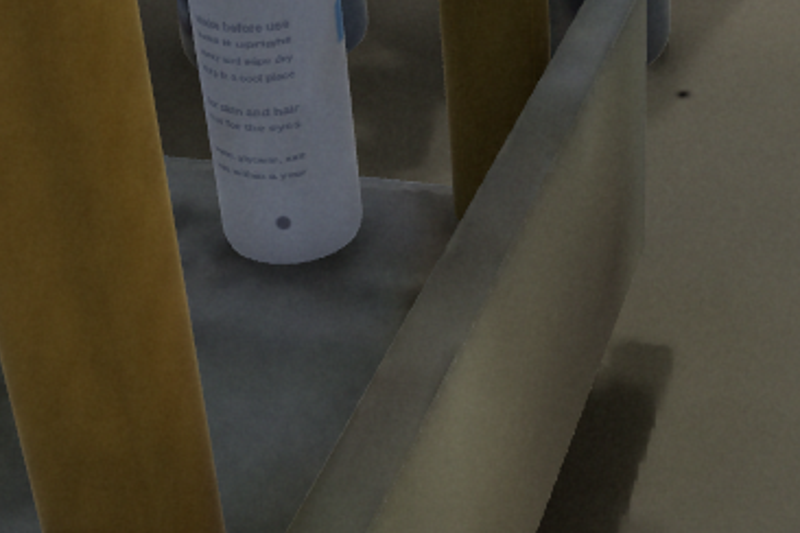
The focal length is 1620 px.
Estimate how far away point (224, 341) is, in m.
0.390
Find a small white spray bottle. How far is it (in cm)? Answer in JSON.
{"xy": [313, 204], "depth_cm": 40.7}
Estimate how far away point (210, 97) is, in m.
0.399
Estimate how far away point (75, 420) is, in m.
0.221
